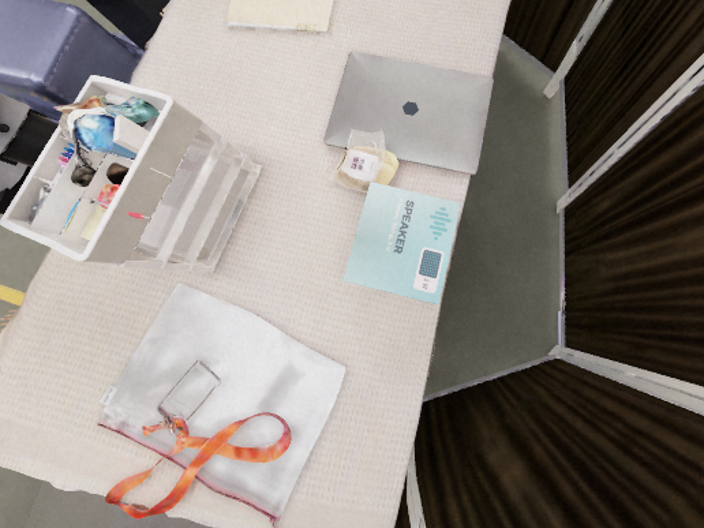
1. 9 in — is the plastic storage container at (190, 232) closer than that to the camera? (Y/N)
N.
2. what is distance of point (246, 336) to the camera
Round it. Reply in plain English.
From the lens, point (246, 336) is about 25 in away.
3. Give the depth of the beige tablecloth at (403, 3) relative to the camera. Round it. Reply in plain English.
The beige tablecloth at (403, 3) lies at roughly 25 in from the camera.
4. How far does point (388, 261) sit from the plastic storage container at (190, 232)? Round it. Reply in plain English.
Point (388, 261) lies at a distance from the plastic storage container at (190, 232) of about 12 in.
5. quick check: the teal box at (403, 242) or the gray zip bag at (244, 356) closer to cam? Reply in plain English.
Looking at the teal box at (403, 242) and the gray zip bag at (244, 356), what sits nearer the lens is the teal box.
